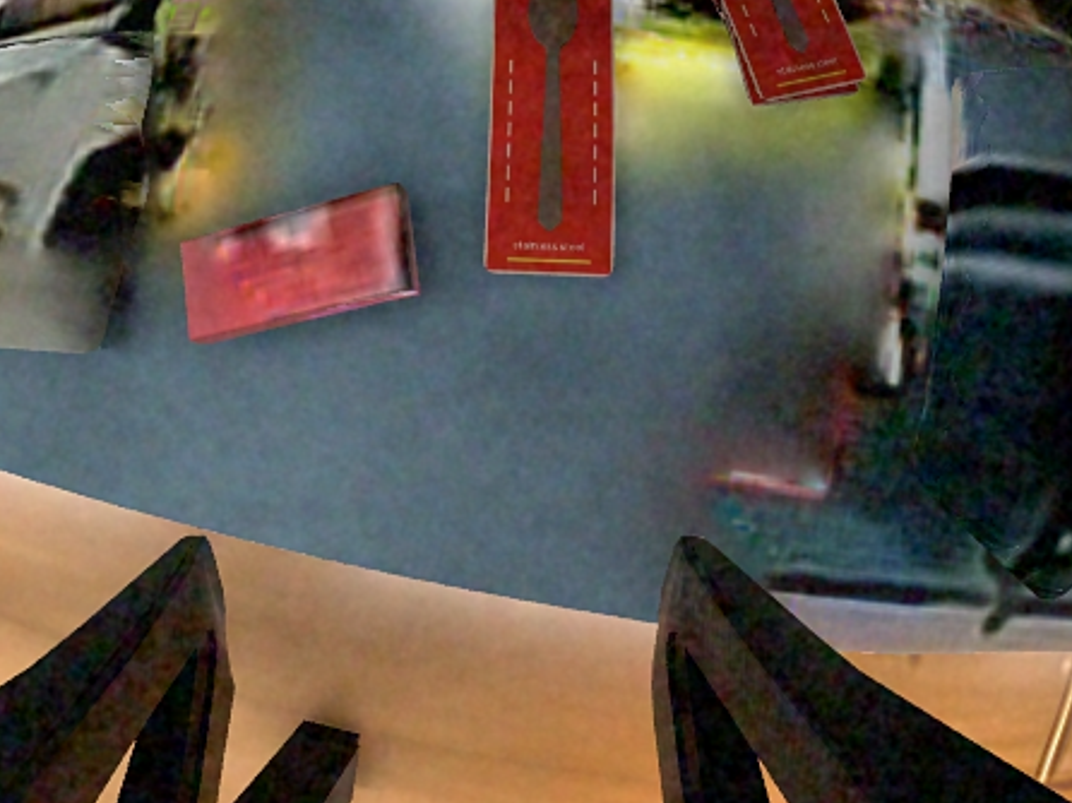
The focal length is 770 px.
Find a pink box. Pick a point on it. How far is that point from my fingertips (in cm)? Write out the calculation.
Where the fingertips would meet: pixel (437, 583), depth ≈ 9.5 cm
Pink box: pixel (332, 236), depth ≈ 24.9 cm
Ahead = object depth - fingertip depth = 24.9 - 9.5 = 15.4 cm
Right of the fingertips ≈ -3.3 cm
Down from the fingertips ≈ -6.9 cm
Straight-line distance = √(ahead² + right² + down²) = √(15.4² + (-3.3)² + (-6.9)²) = 17.2 cm
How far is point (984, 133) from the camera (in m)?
0.168
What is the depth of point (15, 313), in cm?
25.5
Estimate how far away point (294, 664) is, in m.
0.456
